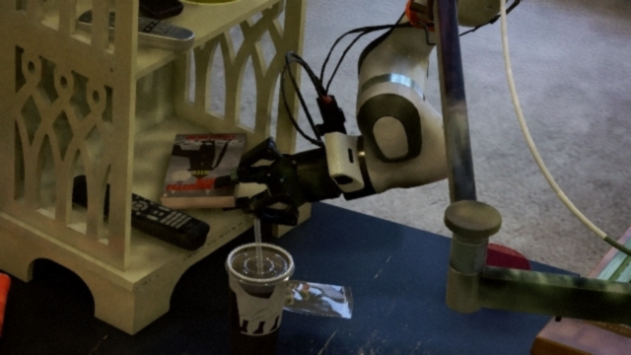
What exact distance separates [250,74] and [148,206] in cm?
140.7

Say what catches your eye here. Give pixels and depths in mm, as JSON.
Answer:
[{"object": "disposable cup", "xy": [254, 302], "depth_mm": 3439}, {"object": "black remote", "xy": [160, 218], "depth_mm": 3600}, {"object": "small clear bag", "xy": [301, 292], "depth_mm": 3642}, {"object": "grey remote", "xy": [165, 38], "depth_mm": 3419}]

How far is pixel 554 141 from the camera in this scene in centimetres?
486.5

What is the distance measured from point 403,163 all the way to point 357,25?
5.495 ft

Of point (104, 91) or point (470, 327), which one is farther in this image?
point (470, 327)

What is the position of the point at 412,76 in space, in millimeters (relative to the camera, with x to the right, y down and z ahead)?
(135, -141, 3554)

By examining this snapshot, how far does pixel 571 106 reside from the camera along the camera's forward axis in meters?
4.986

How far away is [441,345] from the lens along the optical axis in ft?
11.764

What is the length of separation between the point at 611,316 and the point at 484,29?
3042mm

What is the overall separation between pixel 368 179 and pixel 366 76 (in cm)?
14.6

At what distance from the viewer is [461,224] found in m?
2.186

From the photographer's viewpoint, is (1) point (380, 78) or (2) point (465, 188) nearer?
(2) point (465, 188)

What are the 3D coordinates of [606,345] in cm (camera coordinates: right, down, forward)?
(34.9, 20.2, 306.0)

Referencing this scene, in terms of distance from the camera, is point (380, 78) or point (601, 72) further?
point (601, 72)

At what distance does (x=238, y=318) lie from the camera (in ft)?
11.369

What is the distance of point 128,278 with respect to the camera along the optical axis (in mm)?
3519

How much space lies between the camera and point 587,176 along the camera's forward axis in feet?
15.630

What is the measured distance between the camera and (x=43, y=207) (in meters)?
3.654
